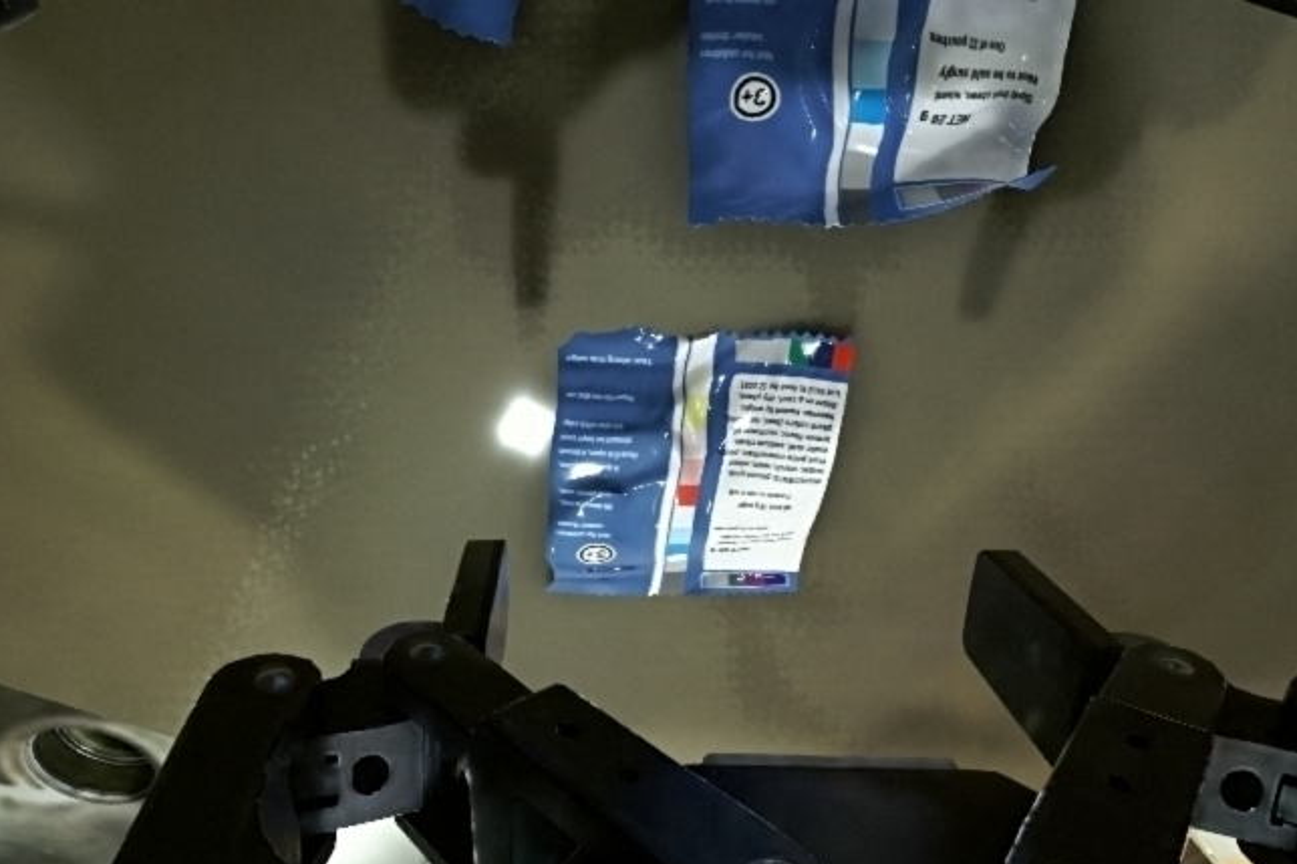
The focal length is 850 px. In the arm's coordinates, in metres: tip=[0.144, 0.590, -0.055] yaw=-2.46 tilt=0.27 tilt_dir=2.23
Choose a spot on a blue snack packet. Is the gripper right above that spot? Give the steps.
Blue snack packet: at (701, 438)
Spot straight below the gripper: (707, 463)
Offset right in the image ≈ -0.002 m
Offset up in the image ≈ 0.005 m
Image right, in the arm's axes = (cos(yaw), sin(yaw)) = (cos(-2.46), sin(-2.46)) = (-0.777, -0.630)
Image up, in the arm's axes = (-sin(yaw), cos(yaw)) = (0.630, -0.777)
Move = offset right × image right + offset up × image up = -0.002 × (-0.777, -0.630) + 0.005 × (0.630, -0.777) = (0.005, -0.003) m
New position = tip + move = (0.144, 0.590) + (0.005, -0.003) = (0.149, 0.587) m
Distance to move = √(0.005² + (-0.003)²) = 0.006 m
Lined up (within 0.02 m)? 0.006 < 0.02, so yes
